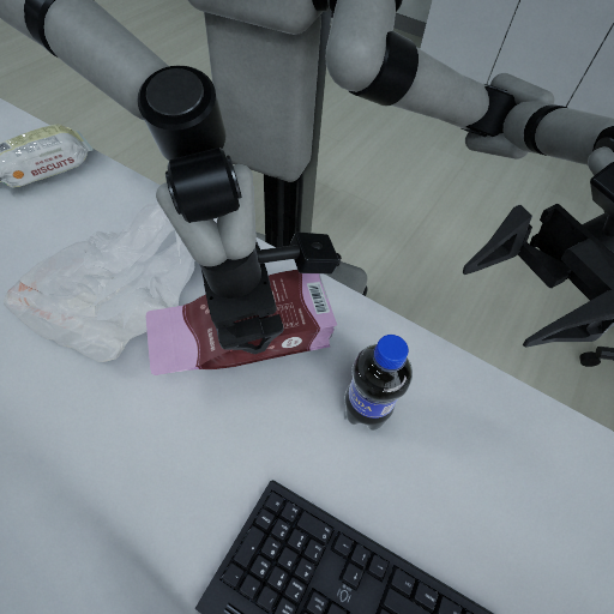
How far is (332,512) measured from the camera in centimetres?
47.8

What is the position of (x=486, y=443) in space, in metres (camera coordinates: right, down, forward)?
(0.215, 0.163, 0.532)

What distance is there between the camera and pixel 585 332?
1.351ft

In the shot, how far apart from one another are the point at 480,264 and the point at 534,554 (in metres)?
0.311

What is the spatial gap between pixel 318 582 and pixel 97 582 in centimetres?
21.4

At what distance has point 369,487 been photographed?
495mm

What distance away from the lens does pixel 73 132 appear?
780mm

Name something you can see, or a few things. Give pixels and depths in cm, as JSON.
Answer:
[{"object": "dark soda bottle", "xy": [381, 390], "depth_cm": 43.6}, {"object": "white plastic bag", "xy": [94, 301], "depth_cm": 57.1}, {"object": "beige snack packet", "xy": [18, 154], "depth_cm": 70.0}]

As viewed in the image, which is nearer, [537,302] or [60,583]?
[60,583]

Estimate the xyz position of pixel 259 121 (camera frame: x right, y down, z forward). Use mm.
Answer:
(-83, -323, 773)

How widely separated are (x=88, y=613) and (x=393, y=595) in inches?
11.36

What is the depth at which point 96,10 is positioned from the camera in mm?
387

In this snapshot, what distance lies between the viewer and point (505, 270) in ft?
5.538

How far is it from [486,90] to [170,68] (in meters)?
0.510

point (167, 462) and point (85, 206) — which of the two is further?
point (85, 206)

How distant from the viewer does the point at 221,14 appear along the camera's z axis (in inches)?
24.99

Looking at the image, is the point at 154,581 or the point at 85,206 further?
the point at 85,206

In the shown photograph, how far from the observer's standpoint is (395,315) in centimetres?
63.0
